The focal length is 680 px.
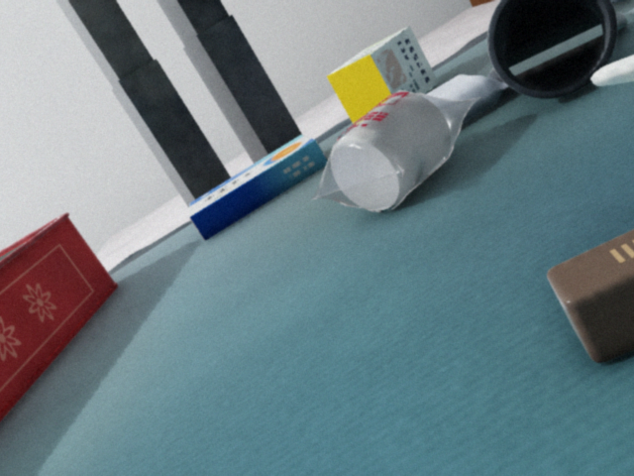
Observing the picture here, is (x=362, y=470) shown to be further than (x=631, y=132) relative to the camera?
No

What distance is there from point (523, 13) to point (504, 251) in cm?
16.1

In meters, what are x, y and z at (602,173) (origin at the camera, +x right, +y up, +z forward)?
(0.084, 0.019, 0.202)

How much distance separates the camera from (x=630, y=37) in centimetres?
31.7

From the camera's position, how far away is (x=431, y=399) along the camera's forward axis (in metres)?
0.147

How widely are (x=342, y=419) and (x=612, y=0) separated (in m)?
0.332

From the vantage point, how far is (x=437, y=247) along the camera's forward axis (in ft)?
0.720

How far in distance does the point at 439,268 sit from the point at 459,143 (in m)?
0.125

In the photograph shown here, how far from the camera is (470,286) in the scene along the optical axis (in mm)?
184

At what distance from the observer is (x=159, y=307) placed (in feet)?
1.124

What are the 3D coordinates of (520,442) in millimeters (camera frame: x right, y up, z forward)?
(36, -36, 121)

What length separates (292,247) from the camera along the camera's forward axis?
12.21 inches

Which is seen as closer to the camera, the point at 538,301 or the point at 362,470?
the point at 362,470

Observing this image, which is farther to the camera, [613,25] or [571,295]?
[613,25]

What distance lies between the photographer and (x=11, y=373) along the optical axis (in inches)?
13.09

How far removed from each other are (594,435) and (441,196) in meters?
0.156

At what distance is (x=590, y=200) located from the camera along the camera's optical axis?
7.48 inches
